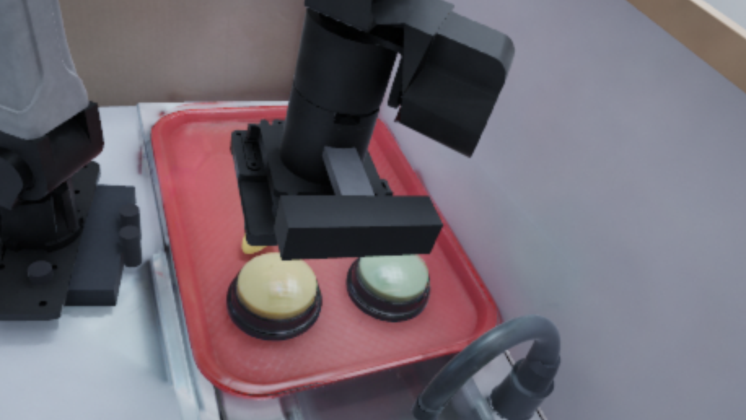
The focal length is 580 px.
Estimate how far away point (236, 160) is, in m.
0.399
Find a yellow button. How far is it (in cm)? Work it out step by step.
Pixel: (267, 290)
Opposite edges: (226, 296), (322, 296)
Size in the image = 322 - 226 = 96 px
Actual size: about 8.9 cm
Depth = focal length * actual size / size in the image = 580 * 8.9 / 96 = 53.8 cm
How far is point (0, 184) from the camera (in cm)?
45.5
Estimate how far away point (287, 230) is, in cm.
30.1
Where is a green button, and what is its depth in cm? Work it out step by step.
Pixel: (404, 295)
Opposite edges: (347, 290), (429, 287)
Size in the image = sqrt((429 - 347)^2 + (290 - 287)^2) = 82 px
Actual size: about 8.4 cm
Depth = focal length * actual size / size in the image = 580 * 8.4 / 82 = 59.4 cm
